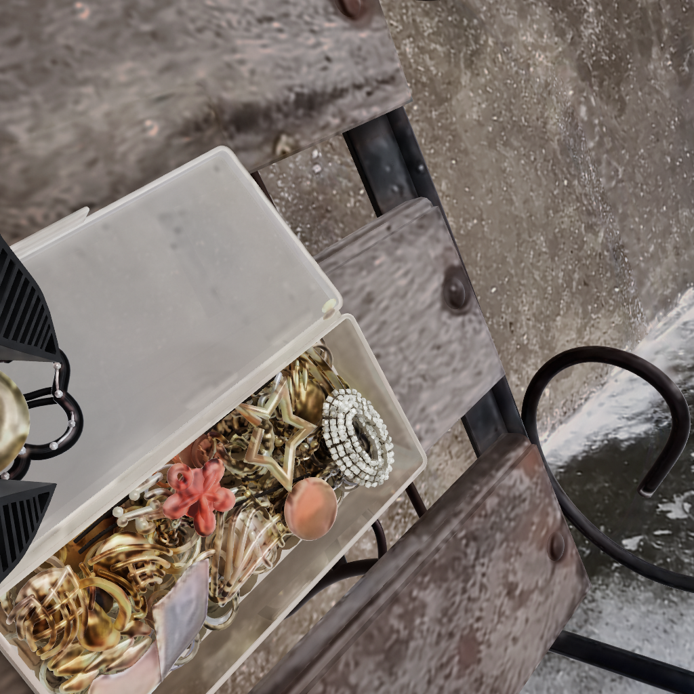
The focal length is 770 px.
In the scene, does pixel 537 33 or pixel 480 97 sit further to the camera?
pixel 537 33

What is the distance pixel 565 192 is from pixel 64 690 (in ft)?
3.795

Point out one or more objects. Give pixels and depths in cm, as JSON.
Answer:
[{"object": "pale folded sheet", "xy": [185, 617], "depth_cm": 24.3}, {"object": "silver rhinestone bracelet", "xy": [333, 415], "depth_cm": 28.6}, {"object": "gold star charm", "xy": [252, 454], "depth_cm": 26.7}, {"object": "black flower clip", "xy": [24, 462], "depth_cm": 21.4}, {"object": "coral flower charm", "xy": [202, 493], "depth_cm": 24.8}, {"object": "shell earring", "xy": [261, 543], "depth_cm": 27.2}]

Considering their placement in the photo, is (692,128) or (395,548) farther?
(692,128)

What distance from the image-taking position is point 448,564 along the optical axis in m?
0.346

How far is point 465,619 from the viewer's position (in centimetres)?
35.0

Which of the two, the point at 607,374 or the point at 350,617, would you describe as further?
the point at 607,374

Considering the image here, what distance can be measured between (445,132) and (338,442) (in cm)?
85.0

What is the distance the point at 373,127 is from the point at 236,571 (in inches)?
8.26

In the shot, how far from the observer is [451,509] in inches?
14.14

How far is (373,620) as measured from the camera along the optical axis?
31.9 cm

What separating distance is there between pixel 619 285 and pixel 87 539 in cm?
122.8

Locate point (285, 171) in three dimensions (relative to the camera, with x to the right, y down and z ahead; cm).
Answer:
(-7.0, -20.0, 87.7)

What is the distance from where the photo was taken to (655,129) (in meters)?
1.419

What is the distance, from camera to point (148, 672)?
237 millimetres

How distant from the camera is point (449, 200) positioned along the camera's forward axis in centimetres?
106.0

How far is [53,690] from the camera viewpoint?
0.229 m

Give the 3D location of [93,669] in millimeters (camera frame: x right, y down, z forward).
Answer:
(-75, 96, 228)
